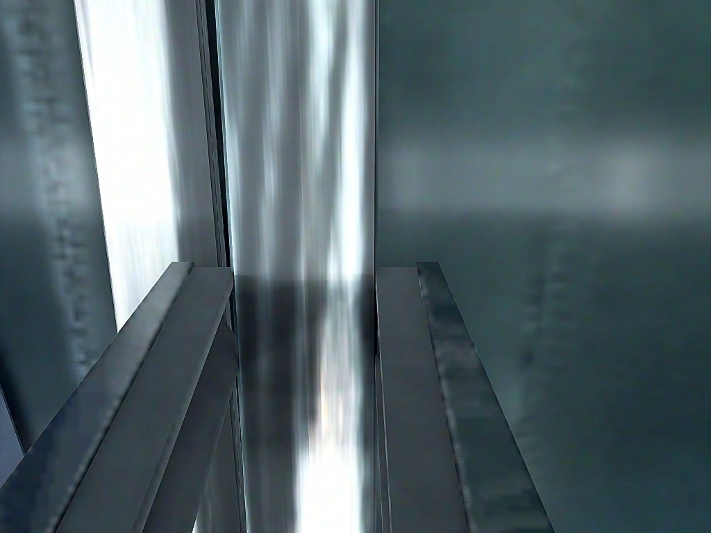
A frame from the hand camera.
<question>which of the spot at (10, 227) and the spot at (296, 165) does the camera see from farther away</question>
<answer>the spot at (10, 227)</answer>
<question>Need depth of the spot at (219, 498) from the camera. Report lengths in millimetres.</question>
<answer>about 159mm</answer>
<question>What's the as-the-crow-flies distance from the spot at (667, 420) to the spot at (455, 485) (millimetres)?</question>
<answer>about 122mm</answer>
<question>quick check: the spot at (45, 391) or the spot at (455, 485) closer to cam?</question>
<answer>the spot at (455, 485)</answer>
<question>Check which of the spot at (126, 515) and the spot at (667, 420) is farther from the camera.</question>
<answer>the spot at (667, 420)</answer>
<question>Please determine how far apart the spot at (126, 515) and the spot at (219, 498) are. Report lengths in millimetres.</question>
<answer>about 104mm</answer>
